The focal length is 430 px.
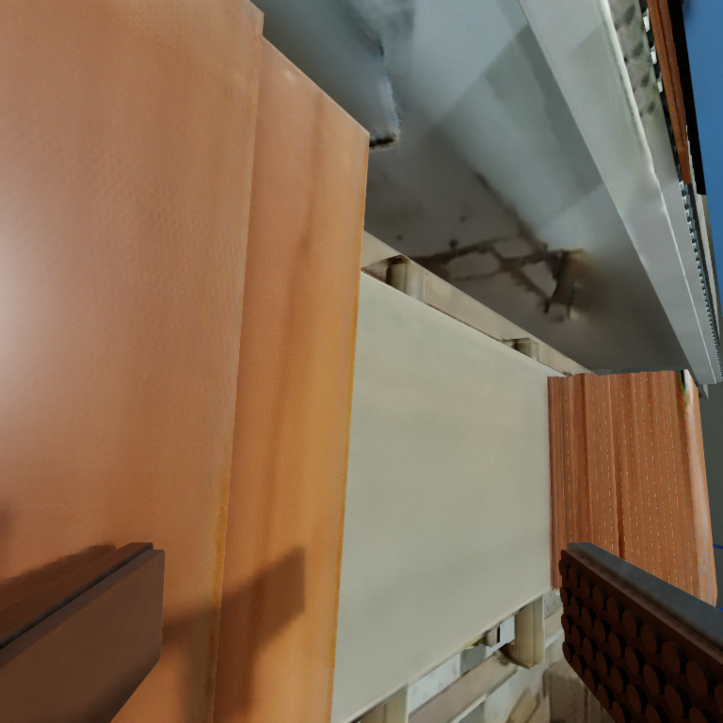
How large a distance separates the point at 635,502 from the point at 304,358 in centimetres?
71.8

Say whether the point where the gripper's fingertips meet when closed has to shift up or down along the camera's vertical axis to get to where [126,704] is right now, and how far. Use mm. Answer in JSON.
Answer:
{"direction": "down", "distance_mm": 36}

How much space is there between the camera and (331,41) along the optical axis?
23.84 inches

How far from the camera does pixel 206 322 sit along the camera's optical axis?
12.7cm

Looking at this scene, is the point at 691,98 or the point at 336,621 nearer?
the point at 336,621

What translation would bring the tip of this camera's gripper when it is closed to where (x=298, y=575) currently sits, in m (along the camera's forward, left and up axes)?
(0.063, 0.023, -0.031)

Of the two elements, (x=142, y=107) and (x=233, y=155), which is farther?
(x=233, y=155)

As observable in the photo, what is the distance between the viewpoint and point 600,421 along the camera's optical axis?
2.395 feet

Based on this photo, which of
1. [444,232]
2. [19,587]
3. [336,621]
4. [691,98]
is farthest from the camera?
[444,232]

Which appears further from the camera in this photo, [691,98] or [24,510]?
[691,98]

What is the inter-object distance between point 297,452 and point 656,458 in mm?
712

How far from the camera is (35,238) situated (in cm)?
9.7

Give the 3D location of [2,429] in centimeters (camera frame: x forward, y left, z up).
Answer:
(9.0, 7.6, -1.4)

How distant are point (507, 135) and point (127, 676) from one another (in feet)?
2.855

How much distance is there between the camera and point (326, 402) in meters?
0.175

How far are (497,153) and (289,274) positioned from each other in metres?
0.781

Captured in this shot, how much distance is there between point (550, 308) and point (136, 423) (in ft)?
5.456

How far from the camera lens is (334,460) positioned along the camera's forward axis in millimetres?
175

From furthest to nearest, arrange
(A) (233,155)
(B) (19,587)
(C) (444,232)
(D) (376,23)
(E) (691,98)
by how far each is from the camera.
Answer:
(C) (444,232)
(E) (691,98)
(D) (376,23)
(A) (233,155)
(B) (19,587)

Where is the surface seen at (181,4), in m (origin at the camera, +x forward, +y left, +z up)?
(0.130, 0.055, 0.109)

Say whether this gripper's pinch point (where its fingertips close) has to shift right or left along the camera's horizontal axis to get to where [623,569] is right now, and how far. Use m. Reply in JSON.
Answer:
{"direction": "right", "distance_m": 0.043}

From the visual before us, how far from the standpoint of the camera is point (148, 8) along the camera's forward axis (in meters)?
0.122

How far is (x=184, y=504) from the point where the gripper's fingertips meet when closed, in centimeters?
5.5

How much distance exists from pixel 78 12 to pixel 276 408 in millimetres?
122

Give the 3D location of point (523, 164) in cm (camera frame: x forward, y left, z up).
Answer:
(82.4, -31.3, 38.0)

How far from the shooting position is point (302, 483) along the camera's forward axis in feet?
0.530

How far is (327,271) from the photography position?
0.182m
